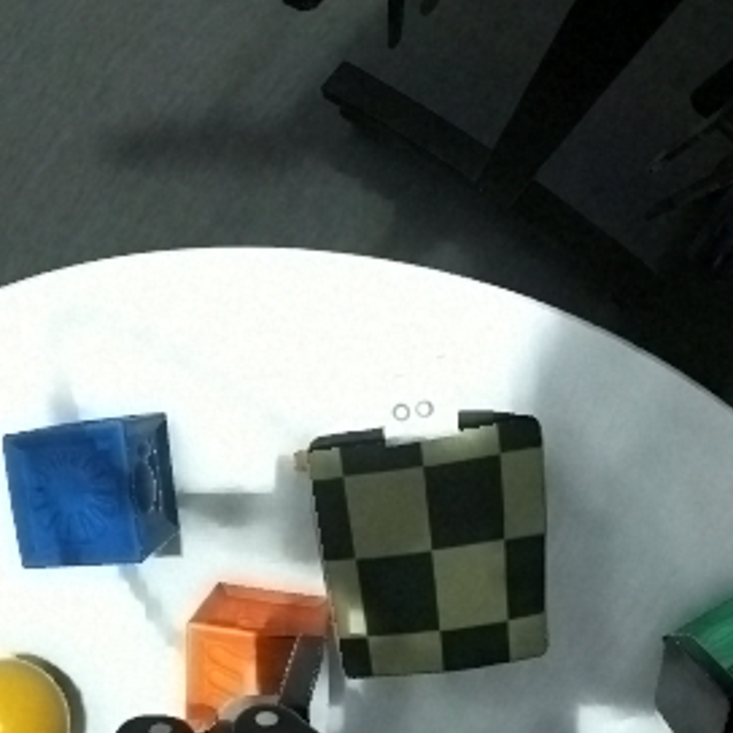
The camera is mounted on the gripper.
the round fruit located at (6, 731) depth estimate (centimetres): 22.4
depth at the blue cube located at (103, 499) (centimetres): 22.9
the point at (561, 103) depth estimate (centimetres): 56.6
